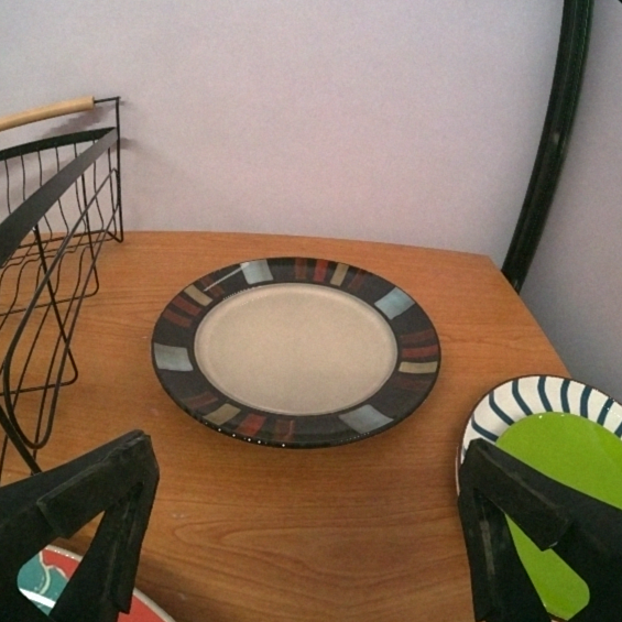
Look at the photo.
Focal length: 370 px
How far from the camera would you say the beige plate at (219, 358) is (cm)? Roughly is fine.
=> 27cm.
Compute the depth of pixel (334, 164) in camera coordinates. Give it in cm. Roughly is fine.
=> 42cm.
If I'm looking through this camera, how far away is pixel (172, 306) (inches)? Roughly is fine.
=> 11in.
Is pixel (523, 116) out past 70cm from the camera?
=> No.
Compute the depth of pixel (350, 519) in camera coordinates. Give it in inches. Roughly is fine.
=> 7in.
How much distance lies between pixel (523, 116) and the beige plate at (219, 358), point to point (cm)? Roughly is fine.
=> 45cm.
